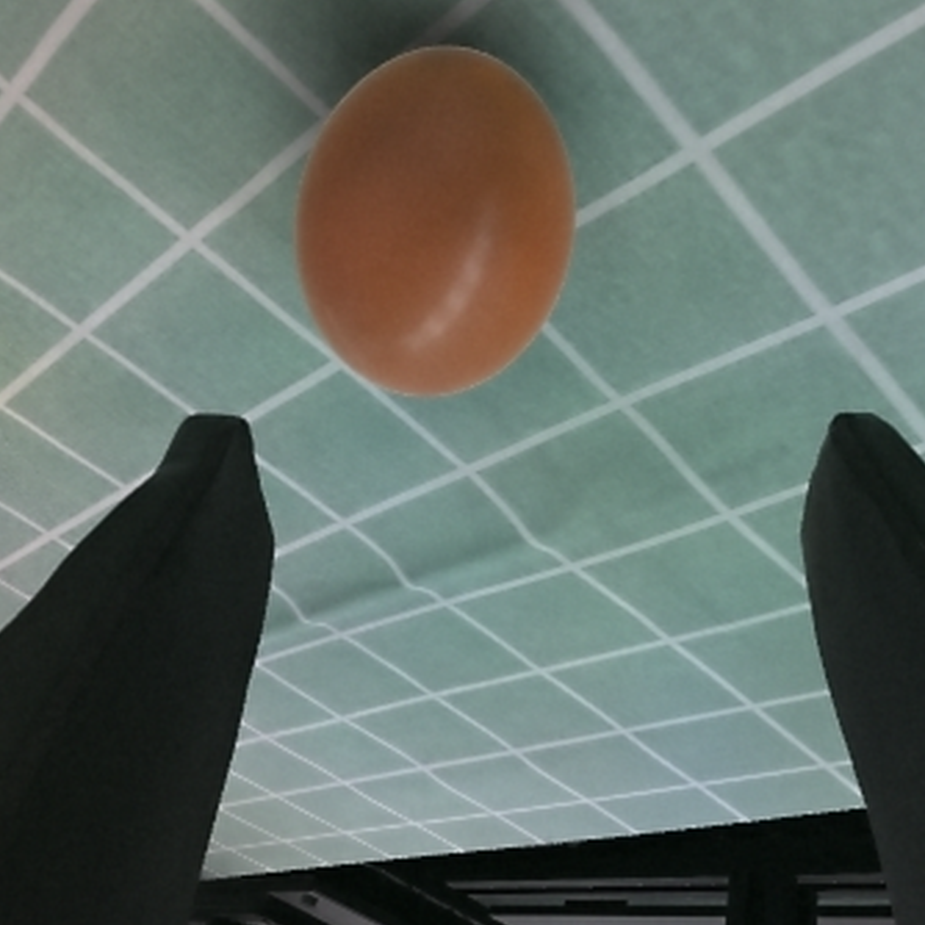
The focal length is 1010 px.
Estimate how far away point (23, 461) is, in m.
0.272
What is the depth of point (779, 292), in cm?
17.6
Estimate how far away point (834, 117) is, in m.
0.152
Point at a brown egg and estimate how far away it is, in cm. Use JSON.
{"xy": [433, 203], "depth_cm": 13.2}
